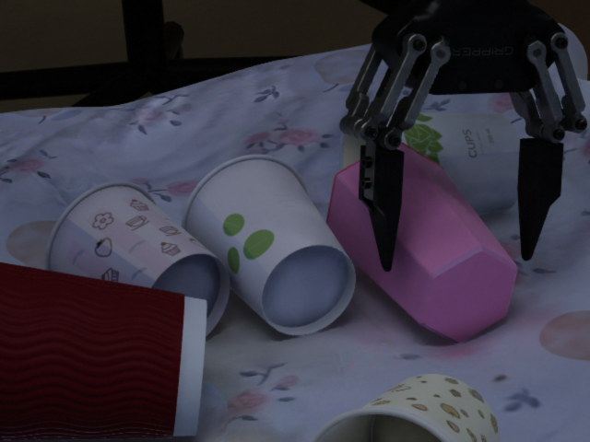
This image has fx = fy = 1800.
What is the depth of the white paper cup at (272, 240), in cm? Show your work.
True size ≈ 10.0 cm
Endpoints: (215, 168), (335, 320)
Size in the image = √((335 − 215)² + (320 − 168)²) = 194 px
Depth = focal length × true size ÷ size in the image = 1800 × 10.0 ÷ 194 = 92.8 cm
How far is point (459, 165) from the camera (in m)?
0.96
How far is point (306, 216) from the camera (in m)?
0.88
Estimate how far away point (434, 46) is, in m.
0.83
